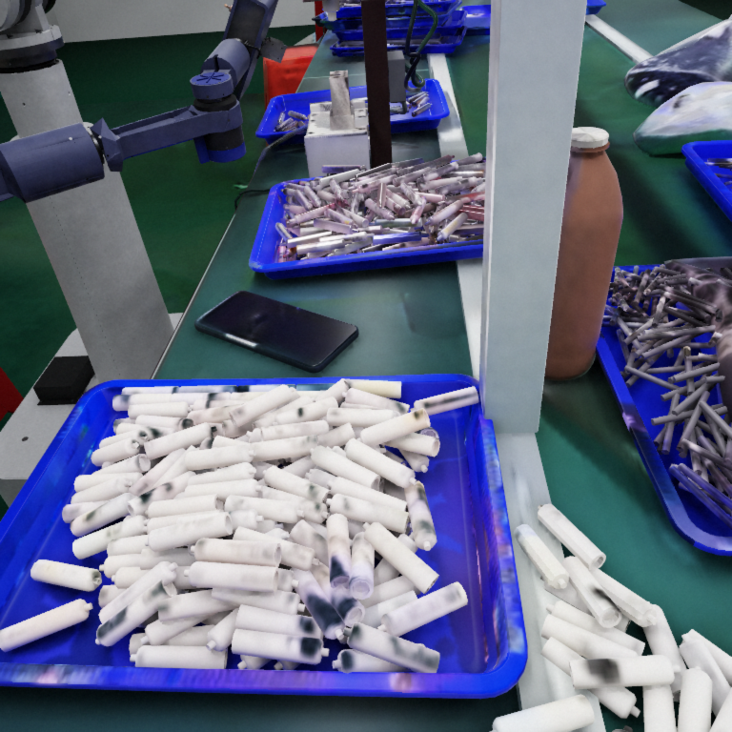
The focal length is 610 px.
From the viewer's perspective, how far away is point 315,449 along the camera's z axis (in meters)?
0.425

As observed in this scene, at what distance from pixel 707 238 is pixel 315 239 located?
1.522 ft

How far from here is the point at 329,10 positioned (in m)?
0.860

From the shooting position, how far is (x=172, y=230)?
2.722m

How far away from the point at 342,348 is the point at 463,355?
117 millimetres

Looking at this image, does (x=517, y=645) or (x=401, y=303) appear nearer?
(x=517, y=645)

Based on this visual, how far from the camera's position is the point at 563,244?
0.456 meters

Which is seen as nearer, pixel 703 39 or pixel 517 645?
pixel 517 645

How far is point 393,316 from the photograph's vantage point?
64.5 cm

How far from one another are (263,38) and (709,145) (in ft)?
2.156

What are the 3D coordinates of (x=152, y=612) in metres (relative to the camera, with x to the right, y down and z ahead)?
(-0.126, 0.145, 0.361)

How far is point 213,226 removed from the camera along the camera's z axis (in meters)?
2.724

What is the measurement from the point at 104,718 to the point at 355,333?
1.244 feet

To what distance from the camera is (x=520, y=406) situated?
1.518 feet

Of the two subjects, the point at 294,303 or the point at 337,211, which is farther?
the point at 337,211

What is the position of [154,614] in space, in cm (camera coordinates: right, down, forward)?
(-13.0, 15.2, 37.6)

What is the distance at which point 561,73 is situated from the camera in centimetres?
32.2
